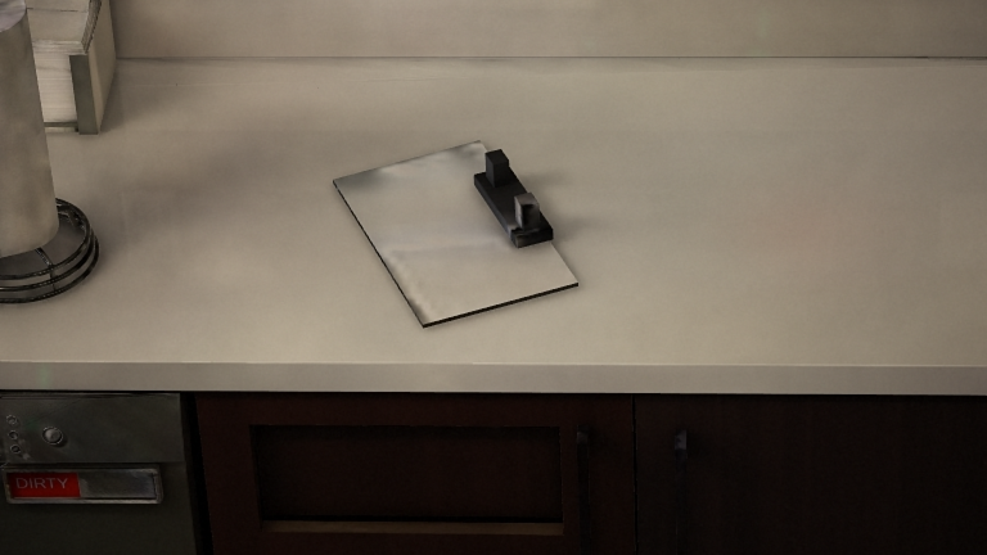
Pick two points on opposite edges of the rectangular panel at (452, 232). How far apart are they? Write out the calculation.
True size ~ 18.6 cm
Endpoints: (376, 254), (539, 209)
Size in the image = sqrt((539 - 376)**2 + (254 - 209)**2) = 169 px
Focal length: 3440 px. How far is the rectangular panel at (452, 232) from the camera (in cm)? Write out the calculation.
Distance from the camera = focal length * true size / size in the image = 3440 * 18.6 / 169 = 378.6 cm
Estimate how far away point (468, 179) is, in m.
3.897
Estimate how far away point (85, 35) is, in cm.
396.1
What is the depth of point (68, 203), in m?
3.843
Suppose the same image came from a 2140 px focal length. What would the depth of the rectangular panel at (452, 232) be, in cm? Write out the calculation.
Distance from the camera = focal length * true size / size in the image = 2140 * 18.6 / 169 = 235.5 cm
